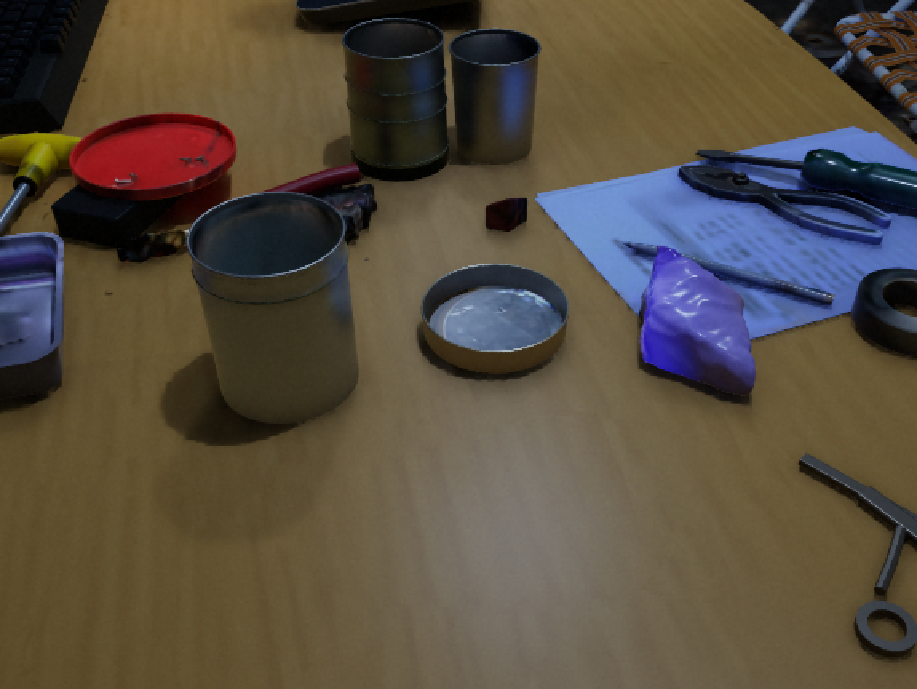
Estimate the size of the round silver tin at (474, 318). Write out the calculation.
True span ≈ 9.2 cm
Edge pixels: (423, 318), (567, 318)
Span in pixels = 567 - 423 = 144 px
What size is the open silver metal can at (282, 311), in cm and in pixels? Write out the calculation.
True span ≈ 13.2 cm
Edge pixels: (256, 193), (306, 420)
Span in pixels = sqrt((306 - 256)^2 + (420 - 193)^2) = 232 px
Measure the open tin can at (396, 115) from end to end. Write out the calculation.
True span ≈ 12.7 cm
Edge pixels: (391, 17), (400, 181)
Span in pixels = sqrt((400 - 391)^2 + (181 - 17)^2) = 164 px
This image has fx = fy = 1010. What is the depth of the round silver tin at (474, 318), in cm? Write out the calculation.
Distance from the camera = focal length * true span / span in pixels = 1010 * 9.2 / 144 = 64.5 cm
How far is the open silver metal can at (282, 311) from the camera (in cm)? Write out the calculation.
Distance from the camera = focal length * true span / span in pixels = 1010 * 13.2 / 232 = 57.5 cm
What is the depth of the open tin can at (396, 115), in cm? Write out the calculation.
Distance from the camera = focal length * true span / span in pixels = 1010 * 12.7 / 164 = 78.2 cm
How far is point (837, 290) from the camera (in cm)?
67.9
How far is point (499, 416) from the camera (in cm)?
58.3
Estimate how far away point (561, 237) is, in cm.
73.0
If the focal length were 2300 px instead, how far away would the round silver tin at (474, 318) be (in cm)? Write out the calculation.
Distance from the camera = focal length * true span / span in pixels = 2300 * 9.2 / 144 = 146.9 cm
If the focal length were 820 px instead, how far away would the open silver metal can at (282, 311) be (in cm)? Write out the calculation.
Distance from the camera = focal length * true span / span in pixels = 820 * 13.2 / 232 = 46.7 cm
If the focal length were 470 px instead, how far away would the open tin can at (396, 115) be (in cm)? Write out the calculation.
Distance from the camera = focal length * true span / span in pixels = 470 * 12.7 / 164 = 36.4 cm
